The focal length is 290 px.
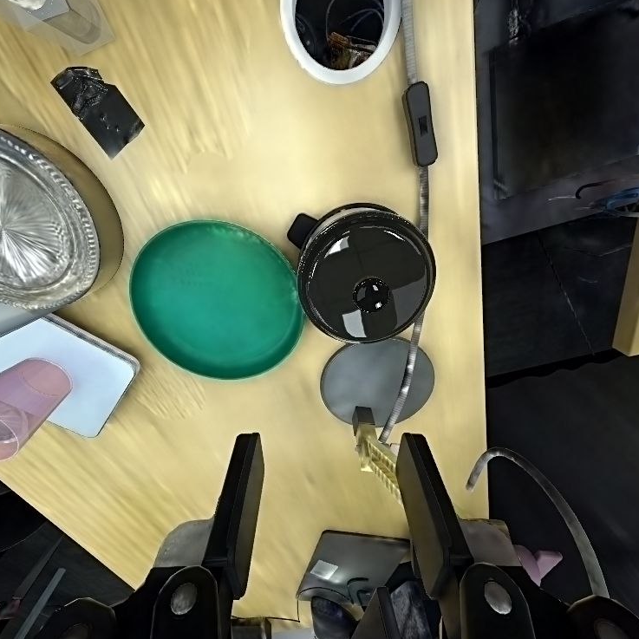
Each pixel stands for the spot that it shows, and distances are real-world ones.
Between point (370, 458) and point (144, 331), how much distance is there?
286 millimetres

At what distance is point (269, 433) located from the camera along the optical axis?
0.427 metres

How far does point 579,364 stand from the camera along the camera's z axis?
4.342 feet

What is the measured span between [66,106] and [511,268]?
1.312m

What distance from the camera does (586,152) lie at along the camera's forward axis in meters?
0.910

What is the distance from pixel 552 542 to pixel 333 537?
0.735 meters

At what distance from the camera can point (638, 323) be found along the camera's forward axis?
454 millimetres

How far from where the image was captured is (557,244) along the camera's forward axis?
1111mm

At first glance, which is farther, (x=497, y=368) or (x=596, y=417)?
(x=497, y=368)

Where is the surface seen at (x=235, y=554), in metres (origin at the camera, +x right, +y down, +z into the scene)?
(-0.020, 0.055, 0.068)

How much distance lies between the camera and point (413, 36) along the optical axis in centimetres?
23.1

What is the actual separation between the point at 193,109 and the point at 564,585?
123.5 centimetres

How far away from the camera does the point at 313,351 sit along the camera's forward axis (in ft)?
1.200

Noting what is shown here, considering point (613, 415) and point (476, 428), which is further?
point (613, 415)

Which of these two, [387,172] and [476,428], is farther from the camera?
[476,428]

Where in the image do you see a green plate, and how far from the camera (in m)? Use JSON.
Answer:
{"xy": [248, 290], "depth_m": 0.325}

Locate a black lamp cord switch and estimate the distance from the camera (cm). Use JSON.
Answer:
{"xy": [418, 107], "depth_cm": 24.3}

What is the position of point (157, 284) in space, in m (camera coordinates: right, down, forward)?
(-0.178, -0.037, 0.319)

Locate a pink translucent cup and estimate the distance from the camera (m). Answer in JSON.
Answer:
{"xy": [38, 394], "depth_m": 0.299}

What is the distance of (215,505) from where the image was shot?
0.502 m
